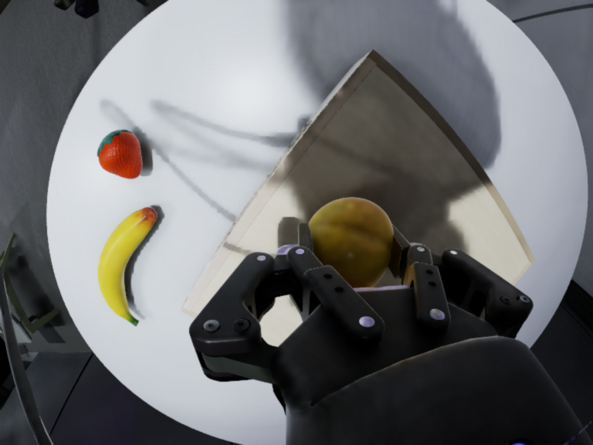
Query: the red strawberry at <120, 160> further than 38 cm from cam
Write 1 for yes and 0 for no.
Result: 0
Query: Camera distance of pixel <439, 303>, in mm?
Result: 79
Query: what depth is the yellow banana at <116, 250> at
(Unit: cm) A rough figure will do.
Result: 23
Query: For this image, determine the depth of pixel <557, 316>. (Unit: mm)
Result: 608
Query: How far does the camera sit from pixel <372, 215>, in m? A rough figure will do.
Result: 0.14
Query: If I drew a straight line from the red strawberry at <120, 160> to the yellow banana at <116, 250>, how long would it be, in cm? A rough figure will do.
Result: 10
